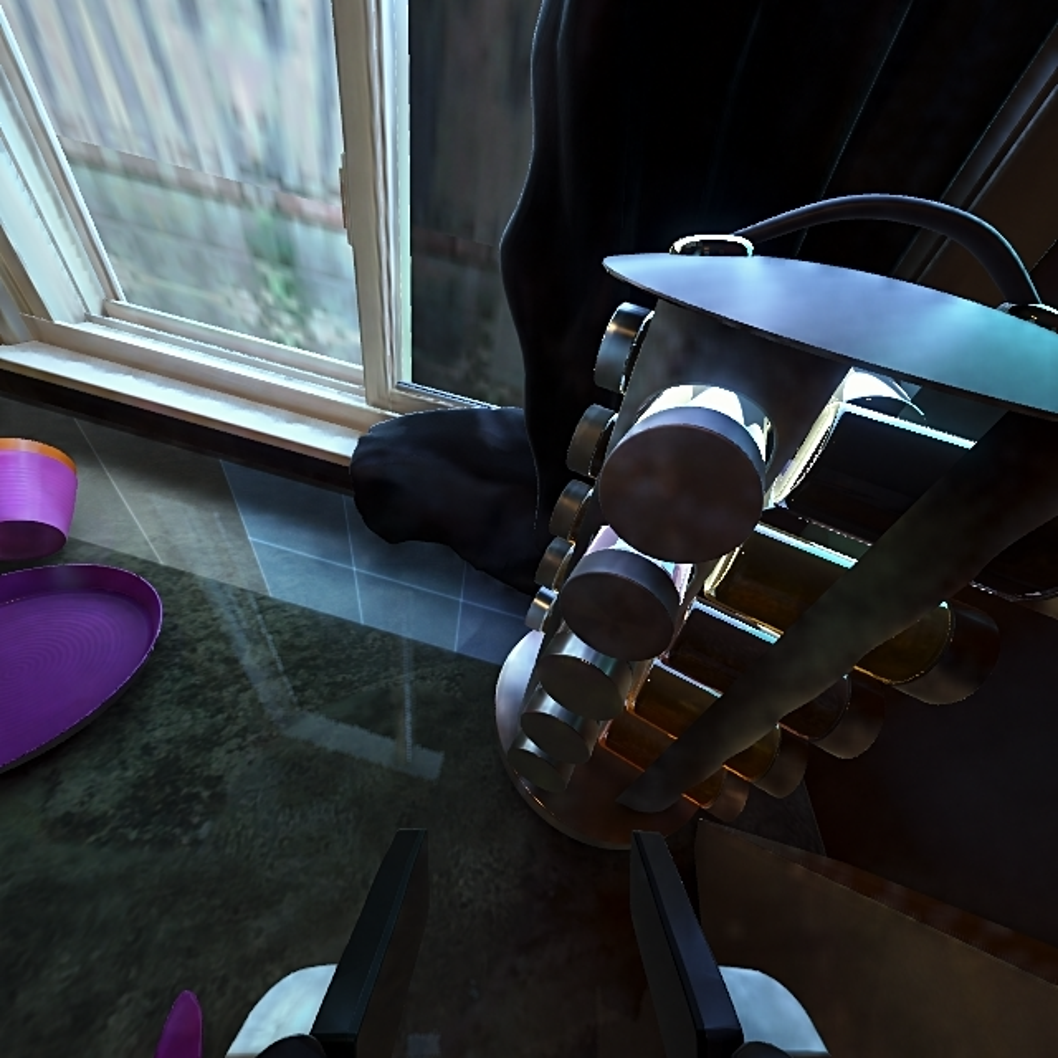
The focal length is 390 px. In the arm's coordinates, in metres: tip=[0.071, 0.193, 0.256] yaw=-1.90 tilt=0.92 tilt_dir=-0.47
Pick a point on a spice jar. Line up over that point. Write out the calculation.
Spice jar: at (957, 655)
Going straight down, the gripper lands at: (460, 934)
Error right in the picture: about 0.155 m
Error up in the picture: about 0.058 m
Picture right, in the arm's axes = (cos(yaw), sin(yaw)) = (cos(-1.90), sin(-1.90)) = (-0.323, -0.946)
Picture up, in the arm's axes = (-sin(yaw), cos(yaw)) = (0.946, -0.323)
Move = error right * picture right + error up * picture up = 0.155 * (-0.323, -0.946) + 0.058 * (0.946, -0.323) = (0.005, -0.165) m
Goal = tip + move = (0.071, 0.193) + (0.005, -0.165) = (0.076, 0.028) m
Length of the move = sqrt(0.005^2 + (-0.165)^2) = 0.165 m
Lined up already (within 0.02 m)? 0.165 >= 0.02, so no
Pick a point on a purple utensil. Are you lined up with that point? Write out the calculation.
Purple utensil: at (182, 1024)
Going straight down, the gripper lands at: (460, 934)
Error right in the picture: about -0.134 m
Error up in the picture: about -0.033 m
Picture right, in the arm's axes = (cos(yaw), sin(yaw)) = (cos(-1.90), sin(-1.90)) = (-0.323, -0.946)
Picture up, in the arm's axes = (-sin(yaw), cos(yaw)) = (0.946, -0.323)
Move = error right * picture right + error up * picture up = -0.134 * (-0.323, -0.946) + (-0.033) * (0.946, -0.323) = (0.012, 0.137) m
Goal = tip + move = (0.071, 0.193) + (0.012, 0.137) = (0.083, 0.330) m
Length of the move = sqrt(0.012^2 + 0.137^2) = 0.138 m
Lined up (within 0.02 m)? 0.138 >= 0.02, so no
